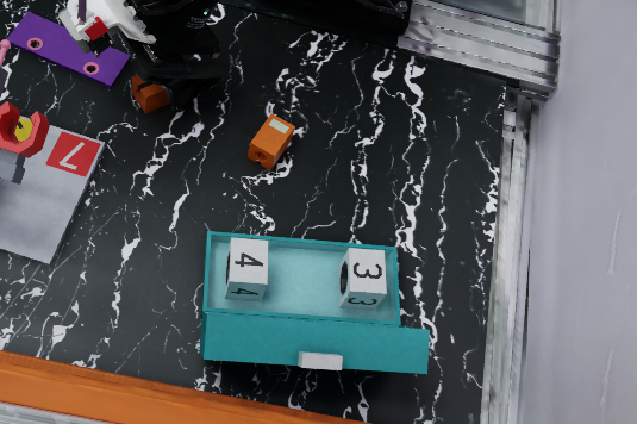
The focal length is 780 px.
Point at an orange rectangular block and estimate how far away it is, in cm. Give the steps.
Position in the image: (273, 138)
Edge pixels: (256, 162), (288, 115)
Apparent size = √((288 - 256)² + (162 - 115)²) = 57 px
True size ≈ 6.5 cm
Depth = focal length × true size / apparent size = 780 × 6.5 / 57 = 88.9 cm
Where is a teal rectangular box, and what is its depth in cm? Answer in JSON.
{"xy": [303, 329], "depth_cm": 67.5}
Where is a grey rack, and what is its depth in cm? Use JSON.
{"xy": [35, 182], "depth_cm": 80.1}
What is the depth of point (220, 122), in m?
0.88
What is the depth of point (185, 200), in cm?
82.6
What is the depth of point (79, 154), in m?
0.82
